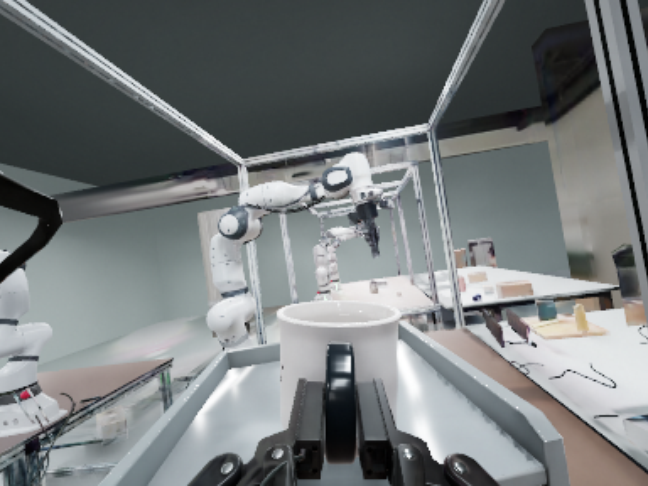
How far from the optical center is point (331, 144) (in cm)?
168.1

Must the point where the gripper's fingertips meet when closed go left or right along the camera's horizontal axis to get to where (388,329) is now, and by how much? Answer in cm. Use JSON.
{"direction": "right", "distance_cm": 3.4}

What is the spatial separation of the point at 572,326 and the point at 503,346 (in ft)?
1.291

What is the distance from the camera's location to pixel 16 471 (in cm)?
105.7

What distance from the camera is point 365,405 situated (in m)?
0.148

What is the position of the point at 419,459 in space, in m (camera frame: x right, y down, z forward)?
(0.037, 0.084, 0.110)

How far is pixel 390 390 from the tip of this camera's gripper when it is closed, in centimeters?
4.3

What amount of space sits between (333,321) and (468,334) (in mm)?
1433

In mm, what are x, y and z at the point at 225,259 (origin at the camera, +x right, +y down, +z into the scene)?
(-355, 59, 1065)

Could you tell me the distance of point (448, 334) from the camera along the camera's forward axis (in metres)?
1.480

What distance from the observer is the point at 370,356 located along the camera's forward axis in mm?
183

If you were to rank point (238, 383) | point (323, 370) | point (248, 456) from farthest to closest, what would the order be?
point (238, 383)
point (248, 456)
point (323, 370)

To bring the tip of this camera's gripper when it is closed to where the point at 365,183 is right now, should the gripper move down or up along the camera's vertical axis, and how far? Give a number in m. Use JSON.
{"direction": "up", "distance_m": 0.298}

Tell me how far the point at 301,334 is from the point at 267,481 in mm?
92

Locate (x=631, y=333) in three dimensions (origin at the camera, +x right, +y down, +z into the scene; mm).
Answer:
(1323, 387, 1181)

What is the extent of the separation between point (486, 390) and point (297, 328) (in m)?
0.209

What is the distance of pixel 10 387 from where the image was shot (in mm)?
1162

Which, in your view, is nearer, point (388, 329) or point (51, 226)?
point (51, 226)

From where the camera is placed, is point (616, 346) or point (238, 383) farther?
point (616, 346)

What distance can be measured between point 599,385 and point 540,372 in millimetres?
159

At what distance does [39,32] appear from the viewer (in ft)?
2.340

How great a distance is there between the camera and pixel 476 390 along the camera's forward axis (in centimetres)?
28.8

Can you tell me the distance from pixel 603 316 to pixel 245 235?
181.4 centimetres

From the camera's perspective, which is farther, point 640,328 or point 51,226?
point 640,328

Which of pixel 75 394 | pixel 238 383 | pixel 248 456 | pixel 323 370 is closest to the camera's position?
pixel 323 370

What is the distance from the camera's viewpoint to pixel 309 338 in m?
0.185

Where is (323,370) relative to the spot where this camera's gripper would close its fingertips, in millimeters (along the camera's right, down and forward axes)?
(-10, -11, 9)
